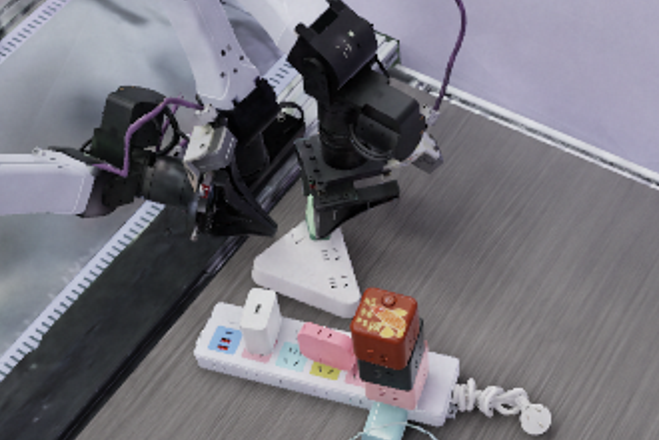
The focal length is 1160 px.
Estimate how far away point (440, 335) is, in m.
1.385
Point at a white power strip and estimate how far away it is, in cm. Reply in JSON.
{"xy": [304, 261], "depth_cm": 140.7}
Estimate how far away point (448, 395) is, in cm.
130.3
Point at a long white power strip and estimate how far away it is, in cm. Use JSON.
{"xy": [220, 353], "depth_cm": 134.8}
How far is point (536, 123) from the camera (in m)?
1.624
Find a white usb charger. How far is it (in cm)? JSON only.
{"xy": [260, 321], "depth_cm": 130.5}
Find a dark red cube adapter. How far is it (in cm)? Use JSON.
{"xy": [392, 347], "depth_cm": 114.9}
